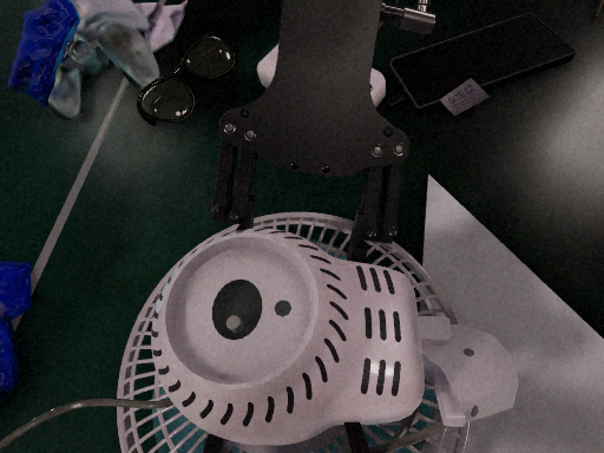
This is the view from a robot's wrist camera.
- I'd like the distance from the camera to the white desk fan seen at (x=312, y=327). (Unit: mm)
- about 138 millimetres
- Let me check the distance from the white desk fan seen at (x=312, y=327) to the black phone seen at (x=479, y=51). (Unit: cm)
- about 38 centimetres
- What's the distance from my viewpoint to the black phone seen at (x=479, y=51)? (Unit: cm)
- about 41 centimetres
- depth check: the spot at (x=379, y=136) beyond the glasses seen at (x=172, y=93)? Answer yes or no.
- no
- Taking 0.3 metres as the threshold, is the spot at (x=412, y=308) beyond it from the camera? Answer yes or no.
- no
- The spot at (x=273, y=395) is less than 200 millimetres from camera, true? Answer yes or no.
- yes
